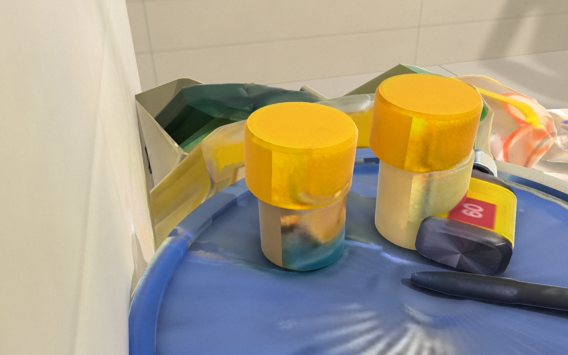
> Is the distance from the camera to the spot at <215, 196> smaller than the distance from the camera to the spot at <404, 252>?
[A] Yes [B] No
[B] No
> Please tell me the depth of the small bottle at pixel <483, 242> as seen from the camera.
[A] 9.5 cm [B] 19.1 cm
[B] 19.1 cm
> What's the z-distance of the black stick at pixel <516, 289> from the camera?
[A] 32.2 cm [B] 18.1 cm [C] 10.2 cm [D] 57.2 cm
[B] 18.1 cm
